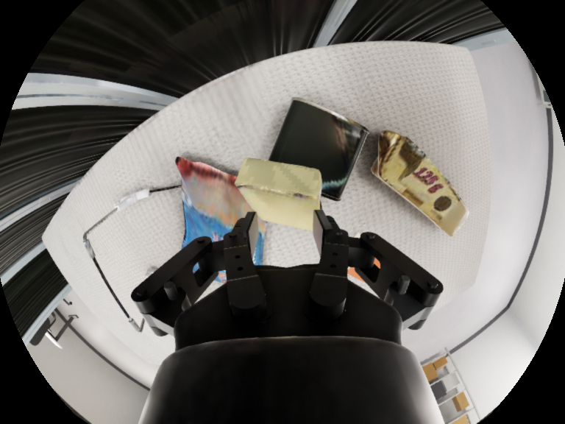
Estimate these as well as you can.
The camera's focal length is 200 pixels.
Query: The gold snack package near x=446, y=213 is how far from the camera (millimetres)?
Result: Around 225 millimeters
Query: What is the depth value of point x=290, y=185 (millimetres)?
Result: Around 153 millimeters
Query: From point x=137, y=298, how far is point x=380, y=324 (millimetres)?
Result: Around 93 millimeters
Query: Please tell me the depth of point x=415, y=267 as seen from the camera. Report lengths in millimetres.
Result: Around 76 millimeters
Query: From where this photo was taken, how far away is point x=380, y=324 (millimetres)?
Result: Around 53 millimeters
